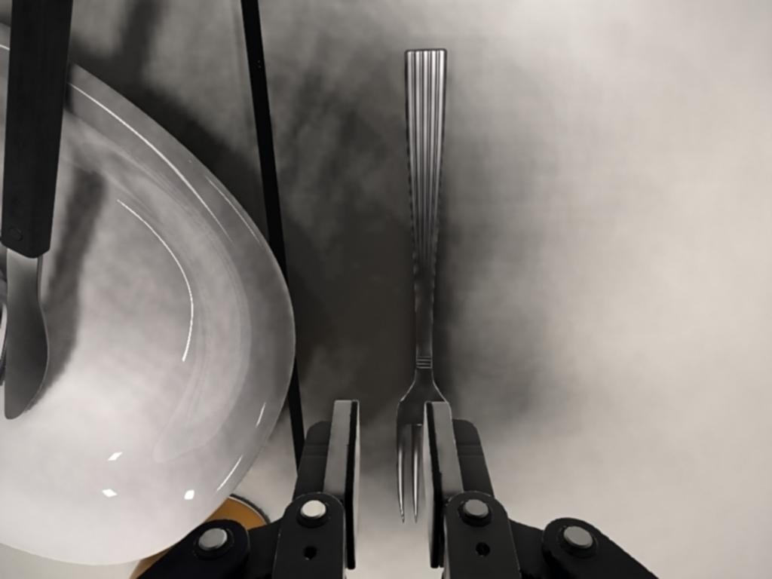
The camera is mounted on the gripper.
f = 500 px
Is the spot at (758, 537) left or right of the gripper, and by how much? Use a full sentence. Measured left/right from the fingertips, the spot at (758, 537) sits 17.2 cm right.
how far left or right do the fingers have to go to be in line with the knife at (31, 191)
Use a full sentence. The arm's lateral step to align the jaws with the knife at (31, 191) is 11.3 cm left.
Is the separation between the ribbed fork at (422, 197) and the tool tip below 18 cm? yes
aligned with the spot at (605, 317) within 4.2 cm? no
